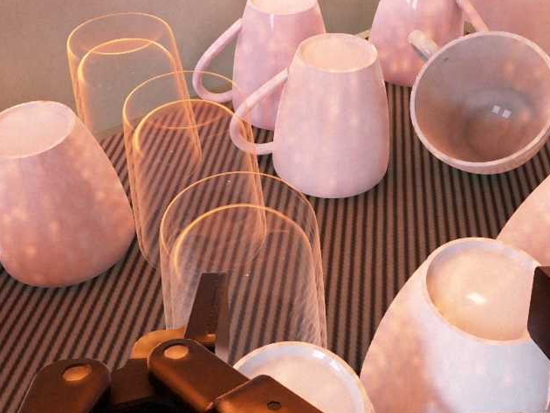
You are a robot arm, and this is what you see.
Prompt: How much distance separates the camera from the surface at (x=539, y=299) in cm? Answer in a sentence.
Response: The camera sees the surface at (x=539, y=299) at a depth of 15.4 cm.

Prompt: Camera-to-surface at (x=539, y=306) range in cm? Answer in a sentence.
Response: From where the picture was taken, the surface at (x=539, y=306) is about 15.4 cm away.

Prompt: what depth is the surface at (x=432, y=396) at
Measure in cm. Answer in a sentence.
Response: The depth of the surface at (x=432, y=396) is 20.9 cm.

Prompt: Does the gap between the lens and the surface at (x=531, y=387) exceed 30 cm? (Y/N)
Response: N

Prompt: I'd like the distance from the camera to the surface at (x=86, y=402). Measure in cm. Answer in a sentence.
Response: Judging by eye, the surface at (x=86, y=402) is 9.9 cm from the camera.

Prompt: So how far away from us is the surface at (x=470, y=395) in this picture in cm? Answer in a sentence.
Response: Seen from the camera, the surface at (x=470, y=395) lies at a depth of 20.1 cm.

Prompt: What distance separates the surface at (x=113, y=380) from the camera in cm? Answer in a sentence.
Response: From the lens, the surface at (x=113, y=380) is about 11.4 cm away.

